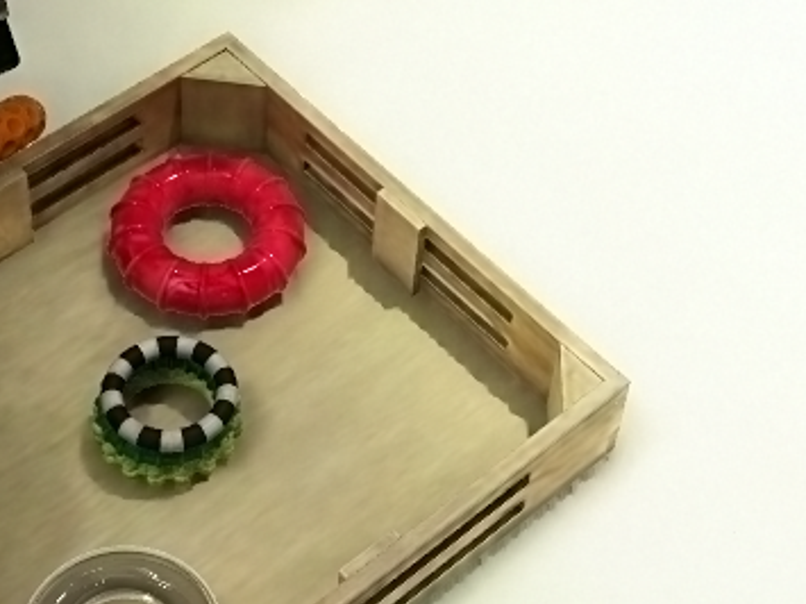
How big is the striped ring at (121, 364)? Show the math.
Real size ~ 6.0 cm
Opposite edges: (100, 393), (237, 393)
Apparent size = 237 - 100 = 137 px
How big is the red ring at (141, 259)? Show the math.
Real size ~ 9.2 cm
Opposite edges: (125, 281), (288, 189)
Apparent size = sqrt((288 - 125)**2 + (281 - 189)**2) = 187 px
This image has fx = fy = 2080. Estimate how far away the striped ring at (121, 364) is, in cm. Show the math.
Distance from the camera = focal length * real size / apparent size = 2080 * 6.0 / 137 = 91.1 cm
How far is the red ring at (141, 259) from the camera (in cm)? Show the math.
Distance from the camera = focal length * real size / apparent size = 2080 * 9.2 / 187 = 102.3 cm
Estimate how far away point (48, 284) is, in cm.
99.8
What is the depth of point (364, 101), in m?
1.100
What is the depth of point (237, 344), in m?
0.986
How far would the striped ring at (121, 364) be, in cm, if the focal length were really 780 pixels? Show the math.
Distance from the camera = focal length * real size / apparent size = 780 * 6.0 / 137 = 34.2 cm
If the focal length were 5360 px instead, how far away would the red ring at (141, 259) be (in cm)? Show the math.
Distance from the camera = focal length * real size / apparent size = 5360 * 9.2 / 187 = 263.7 cm
